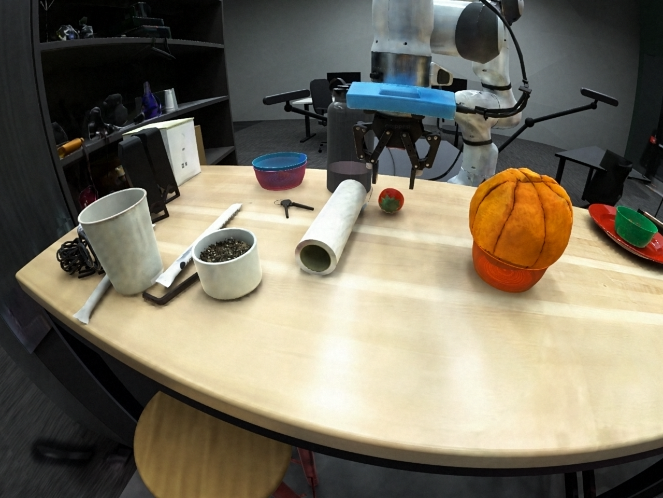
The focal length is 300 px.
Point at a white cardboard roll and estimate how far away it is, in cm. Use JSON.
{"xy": [332, 224], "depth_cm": 38.1}
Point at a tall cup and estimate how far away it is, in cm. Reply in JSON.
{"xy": [121, 234], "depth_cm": 29.2}
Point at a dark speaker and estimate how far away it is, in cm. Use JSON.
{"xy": [137, 157], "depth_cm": 43.8}
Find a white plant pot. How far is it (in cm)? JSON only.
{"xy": [213, 260], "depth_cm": 33.5}
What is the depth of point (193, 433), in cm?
46.2
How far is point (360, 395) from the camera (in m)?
0.24
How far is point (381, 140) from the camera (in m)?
0.44
